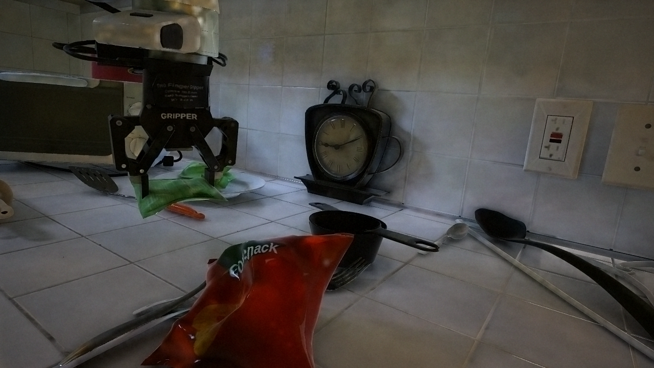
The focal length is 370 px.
Input: Estimate the camera's range to the black clock at 350,136. In millimetres, please.
Output: About 719 mm
Input: At what distance from the camera does the white hanger at 651,352 appear? In millimetres, please.
Output: About 308 mm
Input: For this image, is the green sachet at 193,191 less than 1000 mm away from the camera? Reply YES or NO.
Output: YES
Input: The black serving spoon at 497,222 closer than the red chip bag at 277,327? Reply YES or NO.
Output: NO
Input: Range to the black container at 337,220? In millimetres, please.
Output: About 495 mm
Input: Find the depth of the spatula at 109,189. In millimetres, please.
Output: About 669 mm
Input: Seen from the camera, which is farther off, point 222,183 or point 550,44?
Output: Point 222,183
Input: Would you say point 248,91 lies more than 1300 mm from where the camera is? Reply YES or NO.
Output: NO
